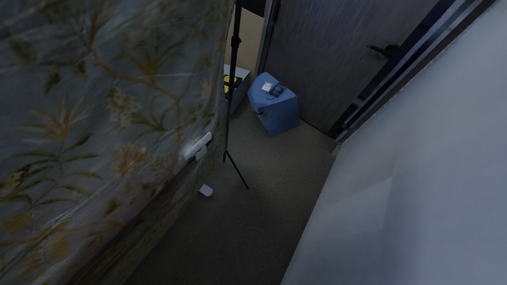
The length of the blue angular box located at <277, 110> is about 2.1 feet.
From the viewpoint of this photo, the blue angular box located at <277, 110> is 5.4 feet away.
